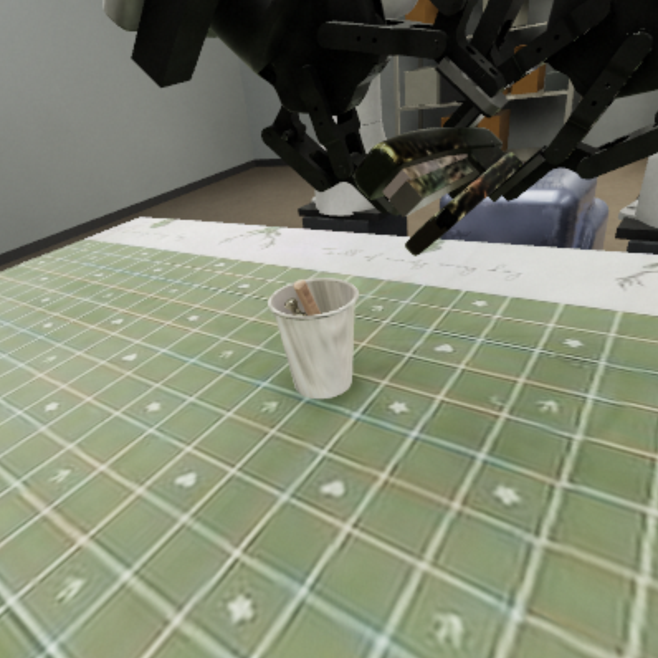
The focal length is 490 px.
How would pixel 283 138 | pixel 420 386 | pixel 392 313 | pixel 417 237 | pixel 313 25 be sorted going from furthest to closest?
pixel 392 313 → pixel 420 386 → pixel 283 138 → pixel 313 25 → pixel 417 237

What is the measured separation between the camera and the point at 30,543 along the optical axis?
303mm

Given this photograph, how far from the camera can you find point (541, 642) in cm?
24.5

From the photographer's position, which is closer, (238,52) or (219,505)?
(238,52)

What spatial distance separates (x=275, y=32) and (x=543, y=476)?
1.027 ft

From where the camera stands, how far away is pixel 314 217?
0.91 metres

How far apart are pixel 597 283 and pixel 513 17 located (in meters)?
0.34

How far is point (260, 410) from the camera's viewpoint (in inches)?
16.25

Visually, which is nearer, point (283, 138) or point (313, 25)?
point (313, 25)

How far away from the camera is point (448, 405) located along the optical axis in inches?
15.80

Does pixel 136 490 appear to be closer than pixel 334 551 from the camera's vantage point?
No

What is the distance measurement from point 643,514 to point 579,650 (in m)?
0.10

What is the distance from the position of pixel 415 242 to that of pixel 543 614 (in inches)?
7.59

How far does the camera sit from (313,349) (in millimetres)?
389

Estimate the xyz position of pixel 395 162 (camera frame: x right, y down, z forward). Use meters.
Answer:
(0.030, -0.081, 0.247)

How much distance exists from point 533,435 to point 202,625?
25.1 centimetres

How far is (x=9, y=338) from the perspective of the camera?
23.03 inches

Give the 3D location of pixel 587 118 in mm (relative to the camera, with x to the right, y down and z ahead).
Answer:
(133, -111, 282)

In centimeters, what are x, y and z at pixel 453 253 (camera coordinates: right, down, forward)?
(15.7, -9.9, 67.7)

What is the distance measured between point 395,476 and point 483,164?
203 millimetres

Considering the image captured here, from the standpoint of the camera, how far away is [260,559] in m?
0.29

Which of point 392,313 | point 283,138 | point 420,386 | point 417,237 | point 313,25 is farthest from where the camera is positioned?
point 392,313

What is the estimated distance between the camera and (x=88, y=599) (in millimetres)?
268
